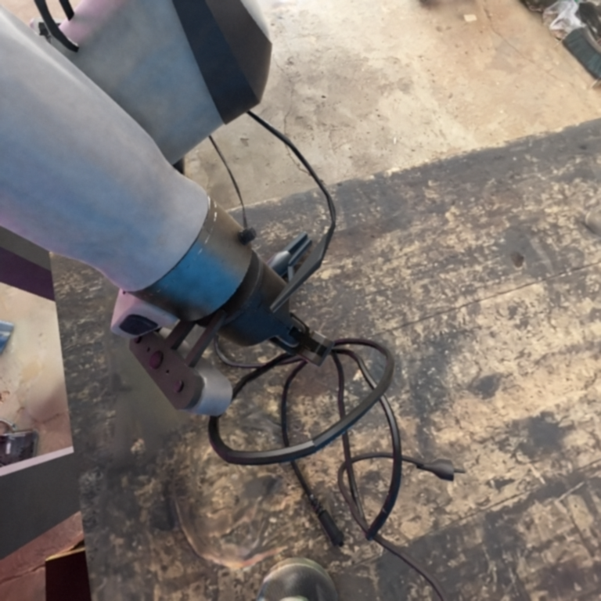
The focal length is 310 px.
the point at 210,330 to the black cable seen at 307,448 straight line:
105 millimetres
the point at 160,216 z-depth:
173 millimetres
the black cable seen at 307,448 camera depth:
189 millimetres
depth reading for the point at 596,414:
516 millimetres
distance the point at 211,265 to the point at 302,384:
347 millimetres
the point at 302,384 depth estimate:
502 millimetres
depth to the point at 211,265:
199 millimetres
